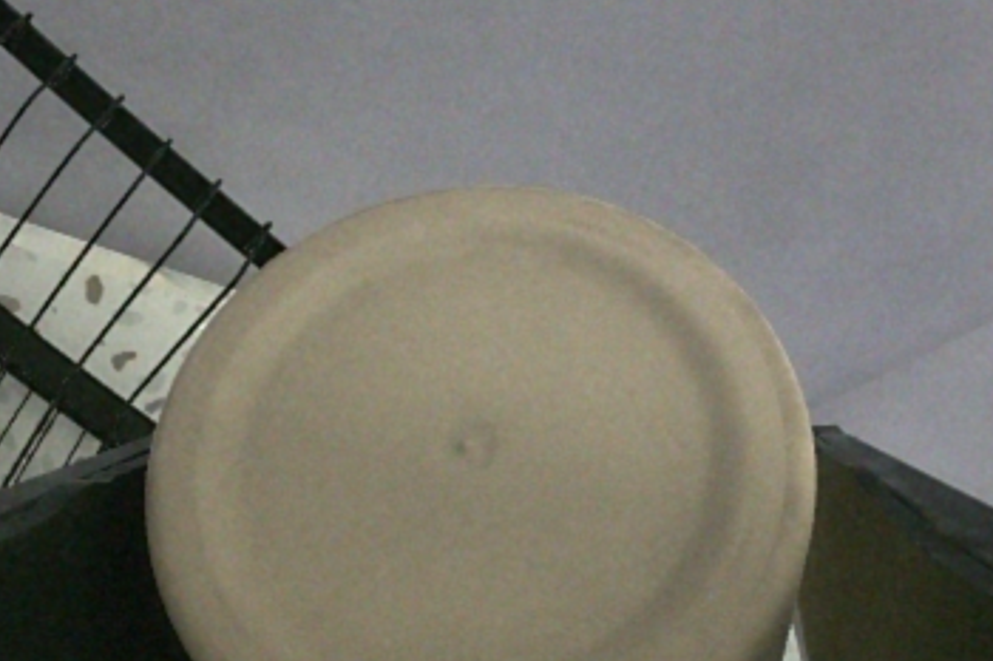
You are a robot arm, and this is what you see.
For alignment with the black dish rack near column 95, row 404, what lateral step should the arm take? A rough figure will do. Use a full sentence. The left-right offset of the black dish rack near column 95, row 404 with respect to the end effector is 25 centimetres left.
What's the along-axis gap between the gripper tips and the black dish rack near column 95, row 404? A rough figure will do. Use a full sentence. The axial distance from the jaws to the black dish rack near column 95, row 404 is 20 centimetres.
